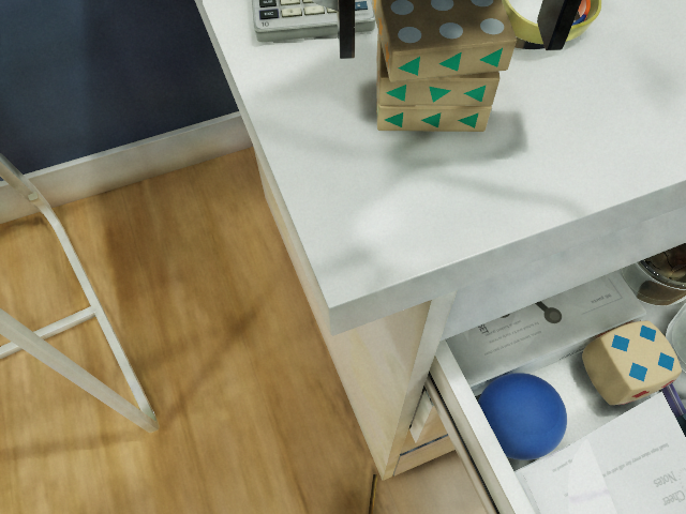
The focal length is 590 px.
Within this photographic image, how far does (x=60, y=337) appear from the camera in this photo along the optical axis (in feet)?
3.47

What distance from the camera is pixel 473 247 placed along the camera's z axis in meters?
0.27

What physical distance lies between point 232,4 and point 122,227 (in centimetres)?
90.0

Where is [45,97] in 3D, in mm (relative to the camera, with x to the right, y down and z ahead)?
(-505, -270, 996)

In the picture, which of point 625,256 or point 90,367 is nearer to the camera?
point 625,256

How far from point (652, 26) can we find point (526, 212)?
159mm

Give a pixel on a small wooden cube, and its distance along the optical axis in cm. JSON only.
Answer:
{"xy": [642, 364], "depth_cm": 44.3}

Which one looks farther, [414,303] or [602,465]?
[602,465]

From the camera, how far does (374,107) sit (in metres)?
0.31

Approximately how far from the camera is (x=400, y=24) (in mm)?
263

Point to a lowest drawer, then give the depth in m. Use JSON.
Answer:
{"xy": [413, 458], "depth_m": 0.840}

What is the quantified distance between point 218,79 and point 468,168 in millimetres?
907

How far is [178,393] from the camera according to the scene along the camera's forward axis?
1004 millimetres

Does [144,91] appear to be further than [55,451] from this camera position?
Yes

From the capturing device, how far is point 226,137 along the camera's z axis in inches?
47.83

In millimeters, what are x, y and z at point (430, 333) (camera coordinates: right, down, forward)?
(57, 50, 382)

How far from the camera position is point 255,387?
1.01 meters

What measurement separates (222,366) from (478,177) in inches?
32.26

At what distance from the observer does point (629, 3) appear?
1.154 ft
